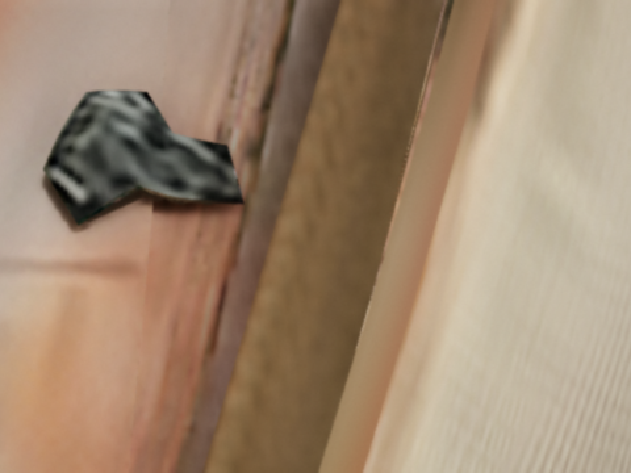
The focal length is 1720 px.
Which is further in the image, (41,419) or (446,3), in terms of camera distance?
(41,419)

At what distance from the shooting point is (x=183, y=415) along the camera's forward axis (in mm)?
274

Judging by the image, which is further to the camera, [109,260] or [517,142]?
[109,260]

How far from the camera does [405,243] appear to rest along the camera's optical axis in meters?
0.114

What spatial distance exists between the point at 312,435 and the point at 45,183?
173 millimetres

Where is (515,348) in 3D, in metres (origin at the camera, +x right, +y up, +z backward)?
(0.015, -0.008, -0.130)

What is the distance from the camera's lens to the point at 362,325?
11.4cm

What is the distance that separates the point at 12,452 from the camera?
0.883 feet

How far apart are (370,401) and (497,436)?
0.022 meters

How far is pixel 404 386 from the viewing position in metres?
0.113

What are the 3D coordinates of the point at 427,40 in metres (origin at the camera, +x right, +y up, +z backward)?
(0.008, 0.014, -0.124)

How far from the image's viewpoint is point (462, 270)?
0.119 m

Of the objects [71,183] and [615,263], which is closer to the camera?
[615,263]

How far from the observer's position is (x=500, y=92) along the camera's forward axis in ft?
0.393

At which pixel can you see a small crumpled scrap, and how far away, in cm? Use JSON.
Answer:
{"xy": [125, 138], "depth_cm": 28.5}

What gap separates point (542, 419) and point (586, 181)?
2.0 centimetres

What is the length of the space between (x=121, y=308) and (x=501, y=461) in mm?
155

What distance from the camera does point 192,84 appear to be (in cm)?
29.8
